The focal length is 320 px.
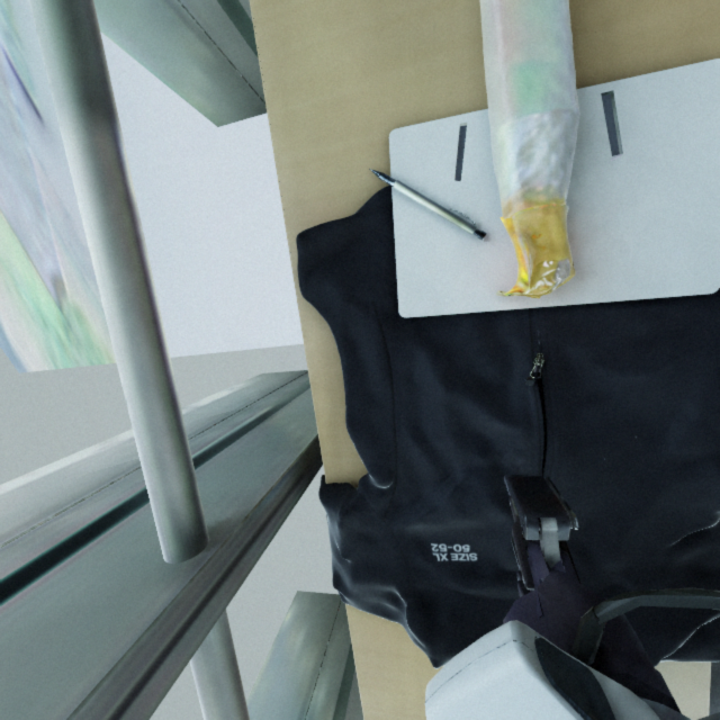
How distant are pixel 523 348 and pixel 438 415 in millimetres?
120

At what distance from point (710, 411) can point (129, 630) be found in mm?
536

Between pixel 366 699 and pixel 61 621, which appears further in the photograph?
pixel 366 699

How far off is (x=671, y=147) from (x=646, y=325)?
0.530 feet

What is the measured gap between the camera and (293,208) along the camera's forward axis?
1.301 feet

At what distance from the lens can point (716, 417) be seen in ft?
1.018

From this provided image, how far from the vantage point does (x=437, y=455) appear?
38.7 cm

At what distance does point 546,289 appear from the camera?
277mm

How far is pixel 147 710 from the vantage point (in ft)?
0.747

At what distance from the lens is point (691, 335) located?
0.311m

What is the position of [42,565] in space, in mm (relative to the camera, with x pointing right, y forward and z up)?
(-320, 322, -207)

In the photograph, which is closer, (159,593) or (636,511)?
(159,593)

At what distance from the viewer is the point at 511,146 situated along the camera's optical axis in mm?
263

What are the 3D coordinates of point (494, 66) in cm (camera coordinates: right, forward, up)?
(11.0, 26.3, 24.1)

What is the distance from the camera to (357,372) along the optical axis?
37.6cm

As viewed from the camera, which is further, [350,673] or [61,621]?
[350,673]

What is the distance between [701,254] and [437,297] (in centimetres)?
24.1
